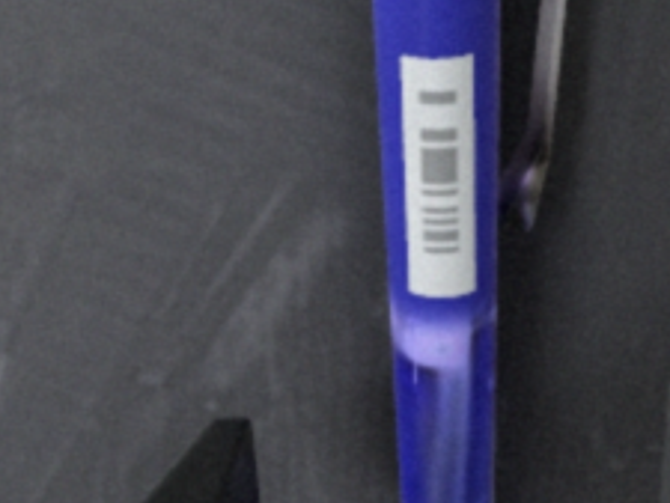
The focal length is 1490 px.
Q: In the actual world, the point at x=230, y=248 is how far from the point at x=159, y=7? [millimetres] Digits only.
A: 22
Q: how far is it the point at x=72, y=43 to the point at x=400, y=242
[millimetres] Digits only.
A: 28
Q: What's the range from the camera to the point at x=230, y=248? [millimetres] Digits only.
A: 119
